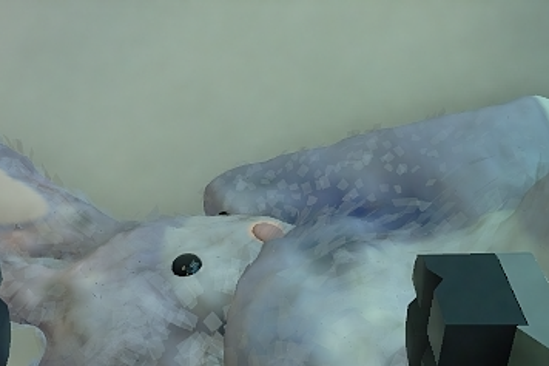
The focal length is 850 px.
1. Is the separation between pixel (185,258) and the tool tip below 62 mm? (yes/no)
no
2. From the wrist camera, does pixel (85,144) show up left or right of the gripper?
left
3. How far to go forward till I'm level with pixel (85,144)? Measure in millimeters. Just the number.
235
